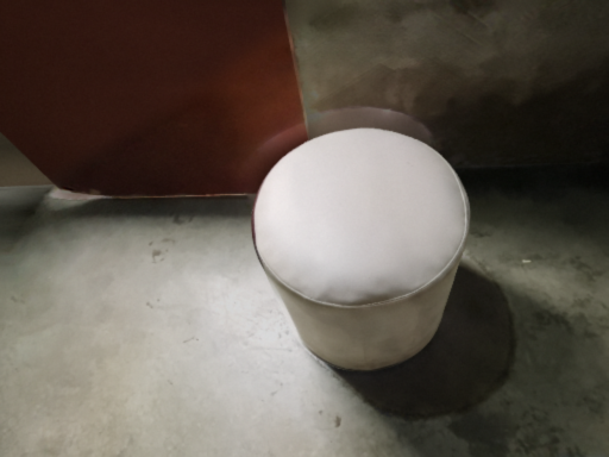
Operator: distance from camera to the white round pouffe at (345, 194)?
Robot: Approximately 31.9 inches
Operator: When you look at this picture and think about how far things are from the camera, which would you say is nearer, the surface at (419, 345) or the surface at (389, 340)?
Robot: The surface at (389, 340)
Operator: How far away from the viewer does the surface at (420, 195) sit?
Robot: Approximately 30.9 inches
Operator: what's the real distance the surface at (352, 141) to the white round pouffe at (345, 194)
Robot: Approximately 5.9 inches
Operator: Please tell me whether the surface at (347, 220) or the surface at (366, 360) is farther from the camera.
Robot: The surface at (366, 360)
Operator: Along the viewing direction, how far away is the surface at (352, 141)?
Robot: Approximately 35.2 inches
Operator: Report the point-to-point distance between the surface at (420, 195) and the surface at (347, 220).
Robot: Approximately 5.8 inches
